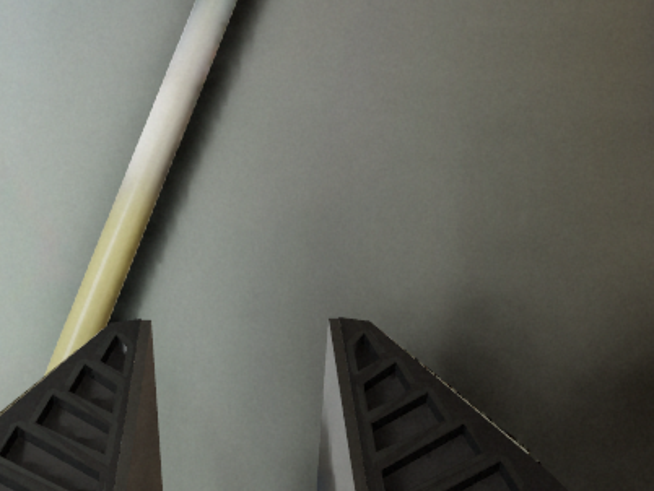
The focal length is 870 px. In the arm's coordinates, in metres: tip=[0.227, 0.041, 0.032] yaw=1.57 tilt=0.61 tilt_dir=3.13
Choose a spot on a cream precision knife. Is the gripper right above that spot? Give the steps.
Cream precision knife: at (101, 282)
Where the gripper would land: (236, 367)
Gap right in the picture ~ -0.019 m
Gap up in the picture ~ 0.013 m
Picture right, in the arm's axes = (cos(yaw), sin(yaw)) = (cos(1.57), sin(1.57)) = (0.001, 1.000)
Picture up, in the arm's axes = (-sin(yaw), cos(yaw)) = (-1.000, 0.001)
Move = gap right * picture right + gap up * picture up = -0.019 * (0.001, 1.000) + 0.013 * (-1.000, 0.001) = (-0.013, -0.019) m
Goal = tip + move = (0.227, 0.041) + (-0.013, -0.019) = (0.214, 0.022) m
Distance to move = sqrt((-0.013)**2 + (-0.019)**2) = 0.023 m
Lined up (within 0.02 m)? 0.023 >= 0.02, so no
